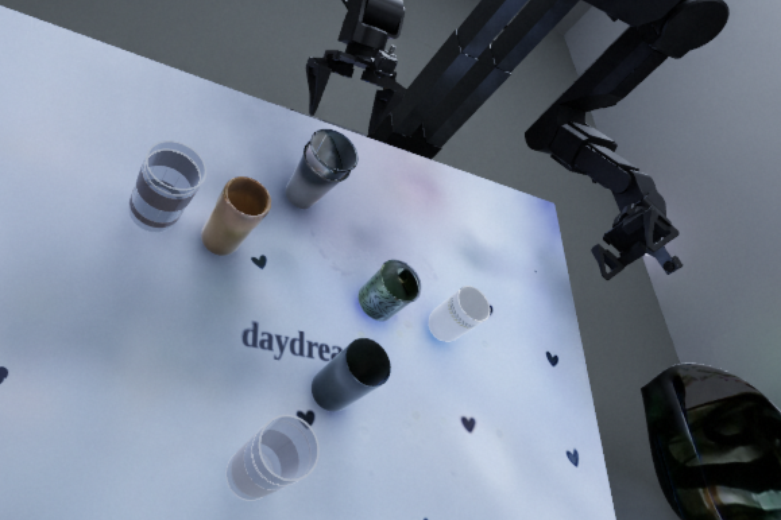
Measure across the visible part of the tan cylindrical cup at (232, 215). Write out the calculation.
Actual size ≈ 6.5 cm
Edges: (214, 206), (256, 227)
Size in the image = √((256 − 214)² + (227 − 206)²) = 47 px
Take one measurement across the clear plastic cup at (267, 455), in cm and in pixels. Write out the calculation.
Actual size ≈ 7.4 cm
Edges: (250, 437), (293, 483)
Size in the image = √((293 − 250)² + (483 − 437)²) = 63 px
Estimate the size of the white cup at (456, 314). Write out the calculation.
Actual size ≈ 10.5 cm
Edges: (431, 331), (485, 296)
Size in the image = √((485 − 431)² + (331 − 296)²) = 64 px
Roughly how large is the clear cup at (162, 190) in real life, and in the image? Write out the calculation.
Actual size ≈ 13.6 cm
Edges: (144, 228), (186, 144)
Size in the image = √((186 − 144)² + (228 − 144)²) = 94 px
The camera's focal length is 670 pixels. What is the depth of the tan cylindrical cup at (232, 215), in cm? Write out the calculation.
Distance = focal length × actual size ÷ size in the image = 670 × 6.5 ÷ 47 = 92.7 cm
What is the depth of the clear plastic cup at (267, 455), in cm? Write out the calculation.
Distance = focal length × actual size ÷ size in the image = 670 × 7.4 ÷ 63 = 78.7 cm
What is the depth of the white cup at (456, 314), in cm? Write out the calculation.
Distance = focal length × actual size ÷ size in the image = 670 × 10.5 ÷ 64 = 109.9 cm
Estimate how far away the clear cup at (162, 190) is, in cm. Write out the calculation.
Distance = focal length × actual size ÷ size in the image = 670 × 13.6 ÷ 94 = 96.9 cm
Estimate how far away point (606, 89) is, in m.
1.366
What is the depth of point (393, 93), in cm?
102.6
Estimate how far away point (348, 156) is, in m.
1.071
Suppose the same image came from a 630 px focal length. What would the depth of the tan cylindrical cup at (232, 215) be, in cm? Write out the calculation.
Distance = focal length × actual size ÷ size in the image = 630 × 6.5 ÷ 47 = 87.1 cm
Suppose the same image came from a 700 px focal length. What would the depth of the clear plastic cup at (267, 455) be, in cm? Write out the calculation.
Distance = focal length × actual size ÷ size in the image = 700 × 7.4 ÷ 63 = 82.2 cm
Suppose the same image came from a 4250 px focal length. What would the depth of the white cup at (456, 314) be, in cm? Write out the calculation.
Distance = focal length × actual size ÷ size in the image = 4250 × 10.5 ÷ 64 = 697.3 cm
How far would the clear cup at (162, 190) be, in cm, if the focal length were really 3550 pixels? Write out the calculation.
Distance = focal length × actual size ÷ size in the image = 3550 × 13.6 ÷ 94 = 513.6 cm
